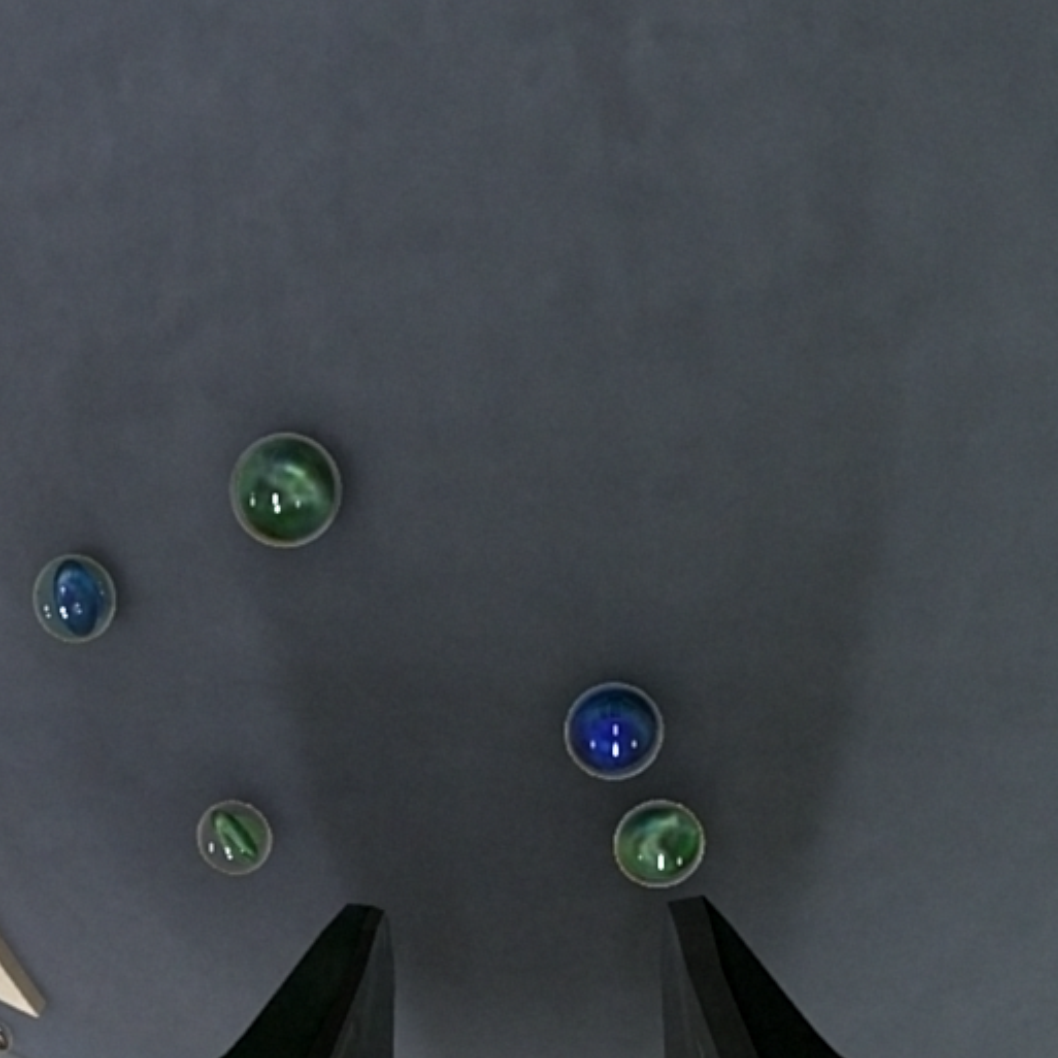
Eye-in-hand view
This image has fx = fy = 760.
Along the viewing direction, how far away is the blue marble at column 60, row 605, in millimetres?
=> approx. 97 millimetres
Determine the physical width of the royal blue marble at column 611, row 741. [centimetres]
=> approx. 1.3 centimetres
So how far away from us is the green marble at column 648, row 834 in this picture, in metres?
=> approx. 0.102 metres
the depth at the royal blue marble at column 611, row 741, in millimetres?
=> approx. 94 millimetres
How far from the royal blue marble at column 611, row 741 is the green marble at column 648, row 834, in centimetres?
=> approx. 2.2 centimetres
